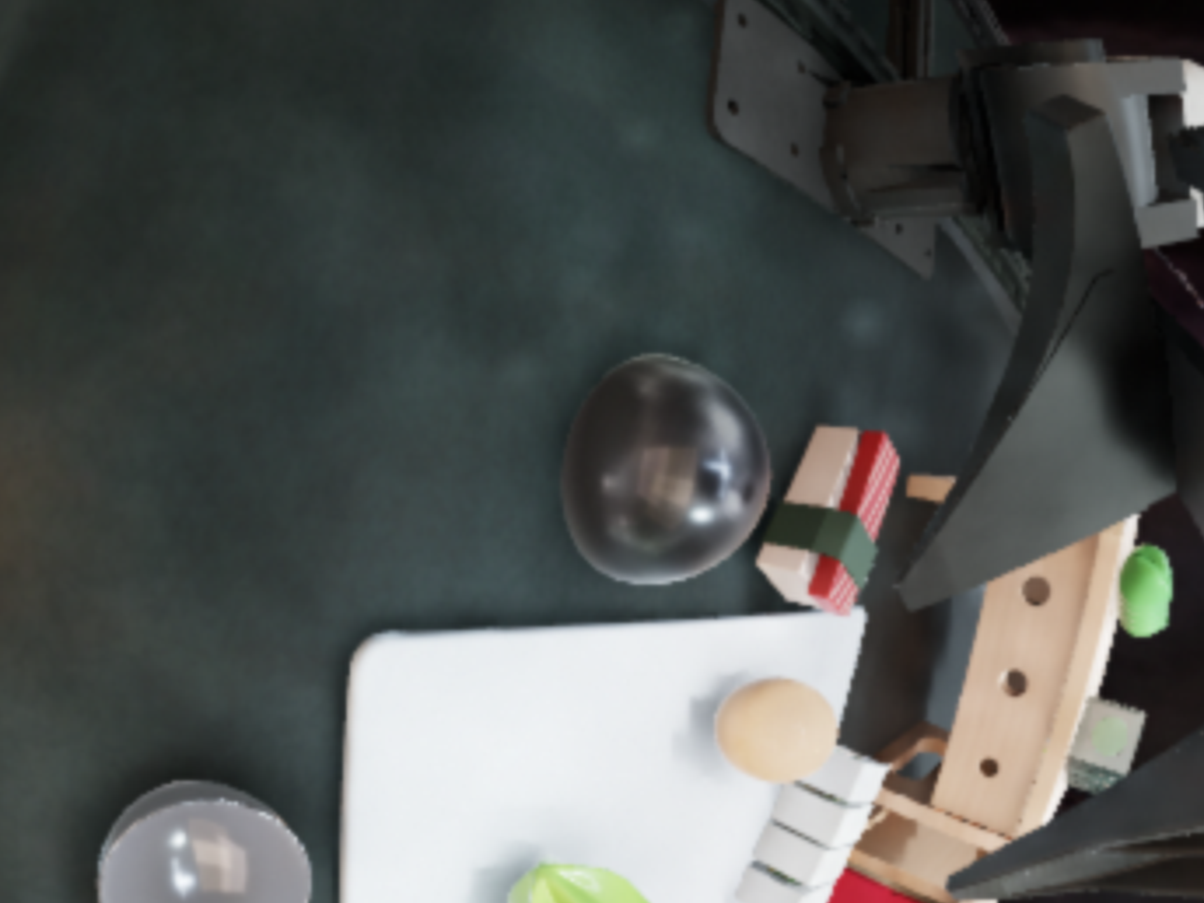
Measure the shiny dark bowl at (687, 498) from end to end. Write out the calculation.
Actual size ≈ 6.6 cm
Edges: (665, 357), (665, 581)
Size in pixels = 581 − 357 = 224 px
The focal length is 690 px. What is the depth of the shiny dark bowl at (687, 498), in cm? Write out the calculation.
Depth = focal length × actual size ÷ size in pixels = 690 × 6.6 ÷ 224 = 20.3 cm
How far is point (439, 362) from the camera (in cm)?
16.4
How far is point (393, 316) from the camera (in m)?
0.15
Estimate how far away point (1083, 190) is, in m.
0.10
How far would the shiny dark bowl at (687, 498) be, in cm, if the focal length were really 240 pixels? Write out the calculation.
Depth = focal length × actual size ÷ size in pixels = 240 × 6.6 ÷ 224 = 7.1 cm
